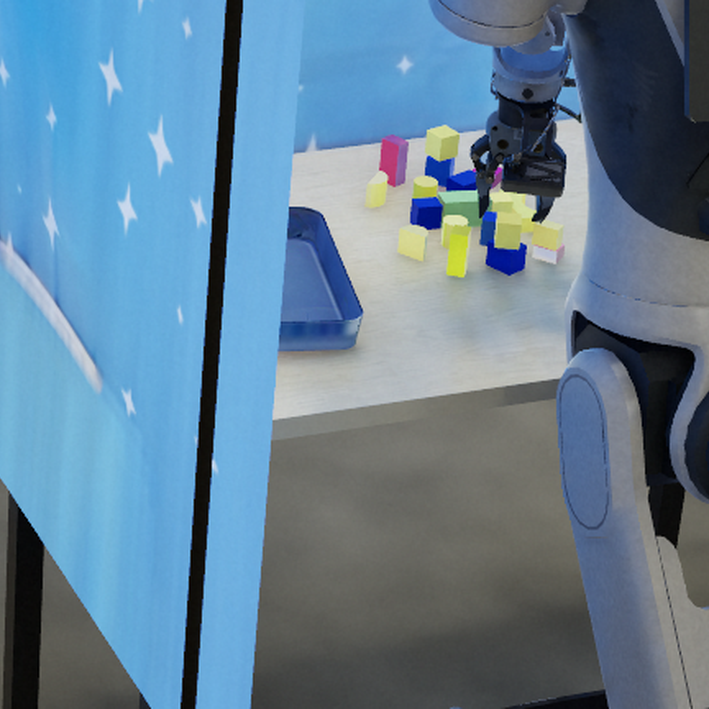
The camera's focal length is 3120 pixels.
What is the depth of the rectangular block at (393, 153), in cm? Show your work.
Real size ≈ 5.9 cm
Endpoints: (391, 185), (395, 136)
Size in pixels = √((395 − 391)² + (185 − 136)²) = 49 px
Distance = focal length × real size / size in pixels = 3120 × 5.9 / 49 = 375.7 cm
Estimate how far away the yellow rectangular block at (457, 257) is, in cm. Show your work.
Real size ≈ 5.6 cm
Endpoints: (456, 275), (461, 226)
Size in pixels = √((461 − 456)² + (275 − 226)²) = 49 px
Distance = focal length × real size / size in pixels = 3120 × 5.6 / 49 = 356.6 cm
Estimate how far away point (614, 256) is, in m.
3.087
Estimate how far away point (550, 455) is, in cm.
465.3
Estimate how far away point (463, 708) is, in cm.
407.1
